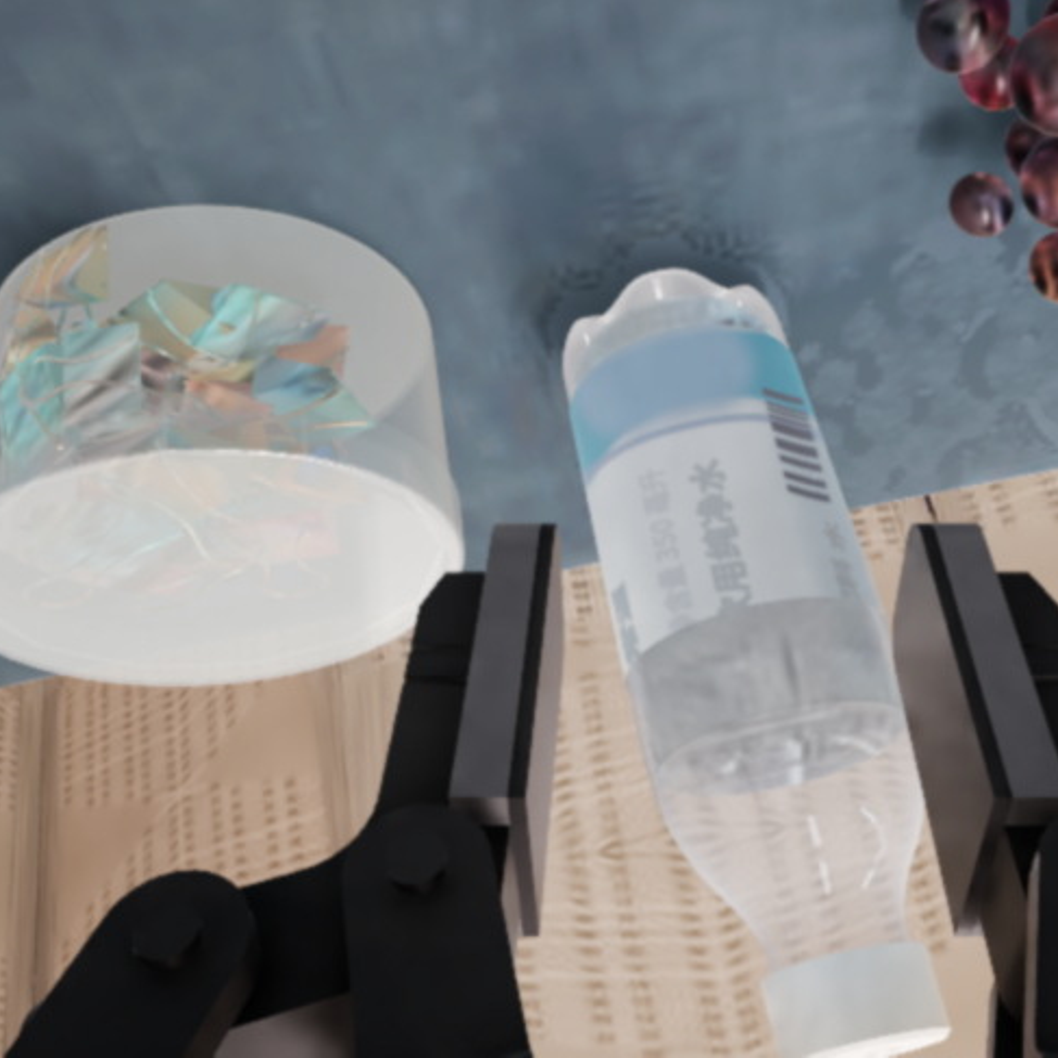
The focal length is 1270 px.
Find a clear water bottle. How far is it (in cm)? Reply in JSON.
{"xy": [754, 726], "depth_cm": 22.8}
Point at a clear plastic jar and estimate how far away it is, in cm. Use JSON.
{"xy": [274, 270], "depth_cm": 25.1}
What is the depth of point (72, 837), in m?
1.190
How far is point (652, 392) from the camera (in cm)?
27.5
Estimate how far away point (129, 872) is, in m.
1.096
